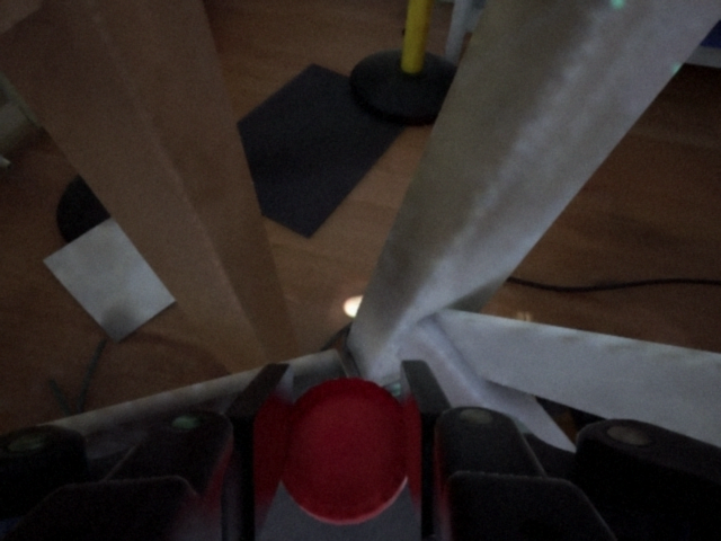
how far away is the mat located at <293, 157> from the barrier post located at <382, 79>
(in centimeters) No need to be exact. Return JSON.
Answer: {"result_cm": 36}
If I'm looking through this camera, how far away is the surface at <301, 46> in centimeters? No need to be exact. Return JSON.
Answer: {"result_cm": 130}
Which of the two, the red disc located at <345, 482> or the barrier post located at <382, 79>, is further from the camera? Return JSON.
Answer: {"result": "barrier post"}
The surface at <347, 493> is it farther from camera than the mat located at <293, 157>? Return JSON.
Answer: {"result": false}
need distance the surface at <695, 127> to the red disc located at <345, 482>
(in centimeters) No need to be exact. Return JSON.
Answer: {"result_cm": 147}
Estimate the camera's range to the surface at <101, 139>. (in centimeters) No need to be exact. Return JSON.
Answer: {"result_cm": 15}
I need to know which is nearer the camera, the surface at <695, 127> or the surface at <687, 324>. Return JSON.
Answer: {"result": "surface at <687, 324>"}
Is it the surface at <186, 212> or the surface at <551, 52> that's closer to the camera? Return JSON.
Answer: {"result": "surface at <551, 52>"}
